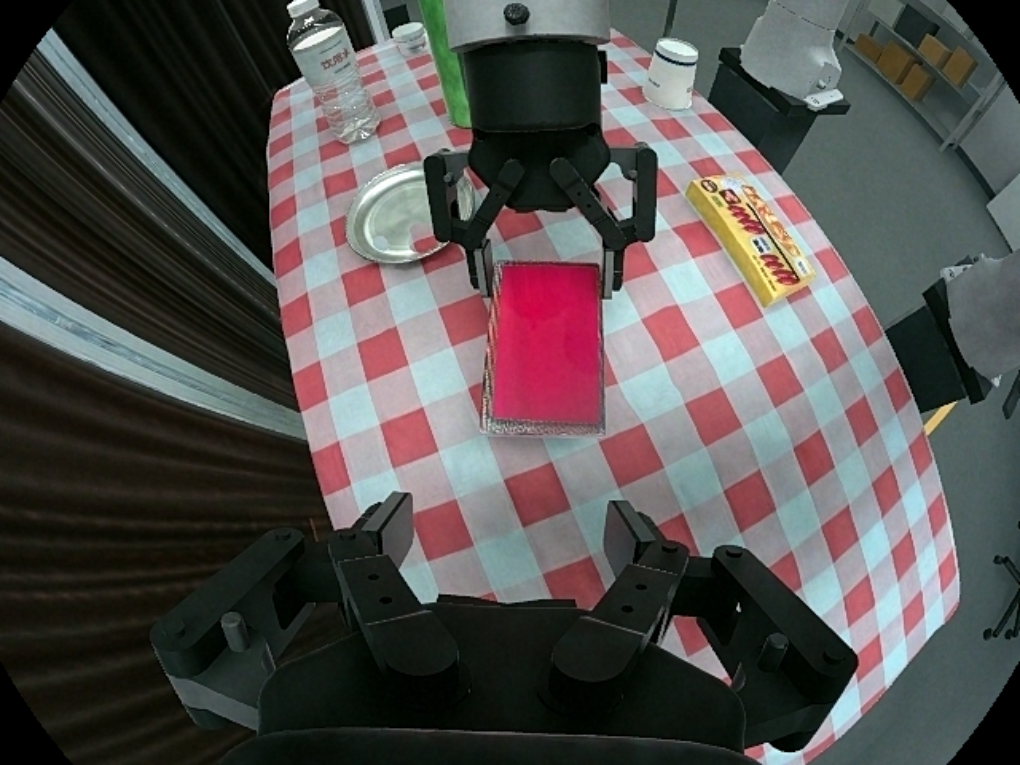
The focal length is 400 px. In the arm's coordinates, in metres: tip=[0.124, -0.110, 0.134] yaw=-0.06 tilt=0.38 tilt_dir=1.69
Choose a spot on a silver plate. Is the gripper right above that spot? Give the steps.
Silver plate: pixel (375, 207)
Spot straight below the gripper: (523, 507)
Gap right in the picture: about -0.169 m
Gap up in the picture: about 0.292 m
Picture right, in the arm's axes = (cos(yaw), sin(yaw)) = (cos(-0.06), sin(-0.06)) = (0.998, -0.060)
Picture up, in the arm's axes = (-sin(yaw), cos(yaw)) = (0.060, 0.998)
Move = gap right * picture right + gap up * picture up = -0.169 * (0.998, -0.060) + 0.292 * (0.060, 0.998) = (-0.151, 0.302) m
Target = tip + move = (0.124, -0.110) + (-0.151, 0.302) = (-0.027, 0.192) m
Length of the move = sqrt((-0.151)^2 + 0.302^2) = 0.338 m
Lined up (within 0.02 m)? 0.338 >= 0.02, so no
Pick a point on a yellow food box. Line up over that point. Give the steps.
Yellow food box: pixel (764, 271)
Spot straight below the gripper: (523, 507)
Gap right in the picture: about 0.225 m
Gap up in the picture: about 0.208 m
Picture right, in the arm's axes = (cos(yaw), sin(yaw)) = (cos(-0.06), sin(-0.06)) = (0.998, -0.060)
Picture up, in the arm's axes = (-sin(yaw), cos(yaw)) = (0.060, 0.998)
Move = gap right * picture right + gap up * picture up = 0.225 * (0.998, -0.060) + 0.208 * (0.060, 0.998) = (0.237, 0.194) m
Target = tip + move = (0.124, -0.110) + (0.237, 0.194) = (0.361, 0.084) m
Length of the move = sqrt(0.237^2 + 0.194^2) = 0.306 m
Lined up to begin with (within 0.02 m)? 0.306 >= 0.02, so no
